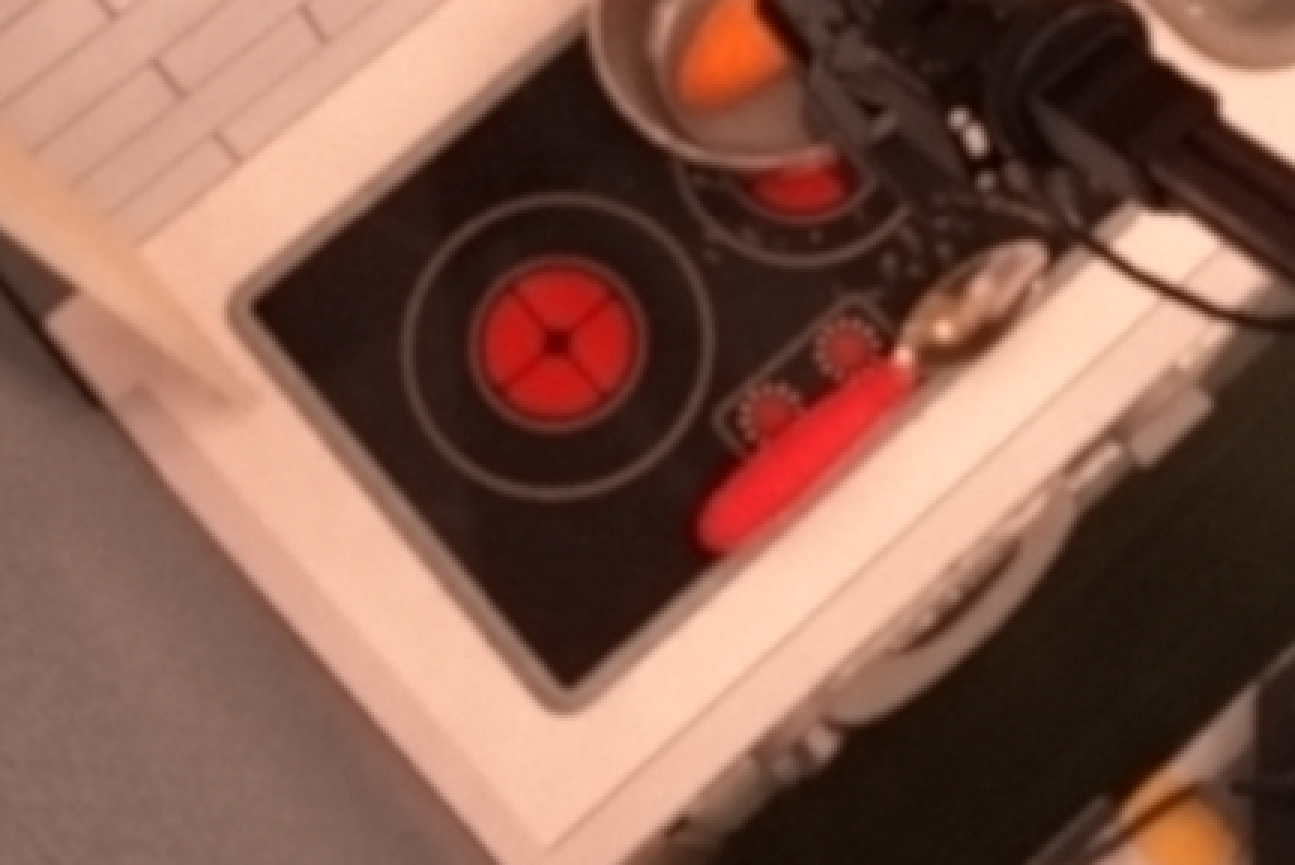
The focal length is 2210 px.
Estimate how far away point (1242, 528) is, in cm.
130.0
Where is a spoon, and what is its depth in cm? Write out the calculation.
Position in the image: (979, 303)
Endpoints: (720, 547), (1042, 248)
Span in the image = √((1042 - 720)² + (547 - 248)²) = 439 px
Actual span ≈ 15.7 cm
Depth = focal length · actual span / span in the image = 2210 · 15.7 / 439 = 79.0 cm
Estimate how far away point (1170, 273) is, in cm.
81.2
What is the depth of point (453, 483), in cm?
78.8
